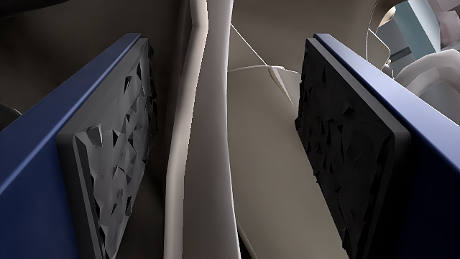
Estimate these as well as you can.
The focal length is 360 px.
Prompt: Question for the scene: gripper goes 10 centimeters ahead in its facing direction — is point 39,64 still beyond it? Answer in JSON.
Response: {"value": false}

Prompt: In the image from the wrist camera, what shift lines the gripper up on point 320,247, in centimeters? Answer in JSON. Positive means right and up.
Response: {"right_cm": 4.8, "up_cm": -10.7}

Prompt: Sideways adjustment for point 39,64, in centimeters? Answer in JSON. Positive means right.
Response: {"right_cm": -8.6}

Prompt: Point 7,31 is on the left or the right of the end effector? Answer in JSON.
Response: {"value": "left"}

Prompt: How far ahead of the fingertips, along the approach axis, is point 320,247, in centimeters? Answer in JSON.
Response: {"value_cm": 4.8}

